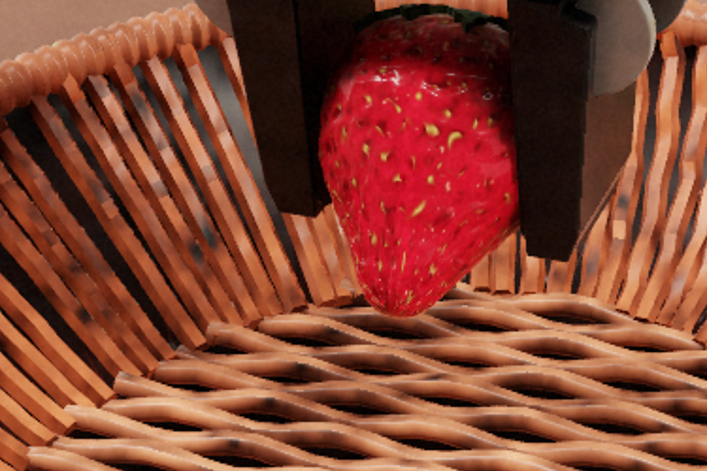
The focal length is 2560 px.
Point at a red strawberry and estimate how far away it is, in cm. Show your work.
Pixel: (427, 100)
Edges: (408, 3), (426, 310)
Size in pixels = sqrt((426 - 408)^2 + (310 - 3)^2) = 308 px
Real size: about 3.9 cm
Depth = focal length * real size / size in pixels = 2560 * 3.9 / 308 = 32.4 cm
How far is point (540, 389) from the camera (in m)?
0.363
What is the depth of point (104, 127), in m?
0.387
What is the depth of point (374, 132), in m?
0.318
